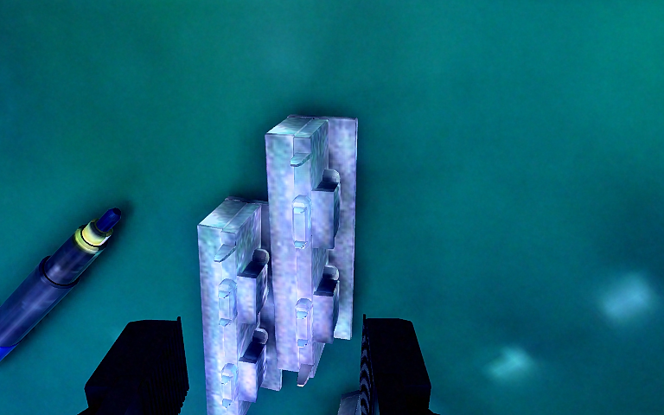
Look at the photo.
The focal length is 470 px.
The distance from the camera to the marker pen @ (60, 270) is 0.19 m.
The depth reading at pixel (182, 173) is 0.18 m.
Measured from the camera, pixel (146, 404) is 0.07 m away.
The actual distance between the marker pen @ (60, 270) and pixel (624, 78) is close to 0.21 m.
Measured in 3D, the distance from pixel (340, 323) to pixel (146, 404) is 0.12 m.
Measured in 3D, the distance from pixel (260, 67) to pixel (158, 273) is 0.10 m.
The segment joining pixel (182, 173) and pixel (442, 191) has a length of 0.10 m.
